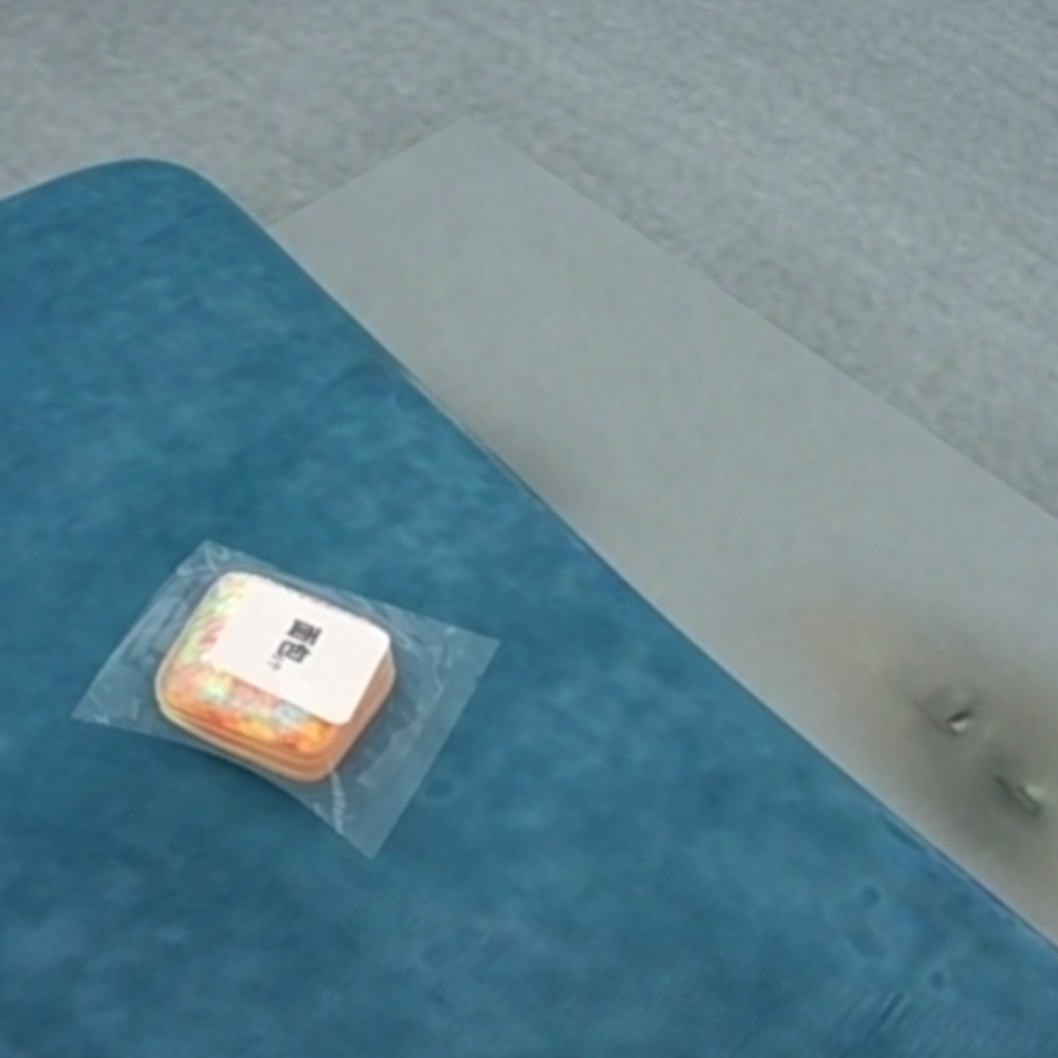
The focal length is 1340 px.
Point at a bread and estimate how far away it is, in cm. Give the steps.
Position in the image: (390, 677)
Edges: (142, 612), (438, 752)
Size in pixels = sqrt((438 - 142)^2 + (752 - 612)^2) = 327 px
Actual size: about 13.5 cm
Distance = focal length * actual size / size in pixels = 1340 * 13.5 / 327 = 55.3 cm
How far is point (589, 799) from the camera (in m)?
0.587
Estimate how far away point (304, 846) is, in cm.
54.4
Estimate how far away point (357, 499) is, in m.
0.653
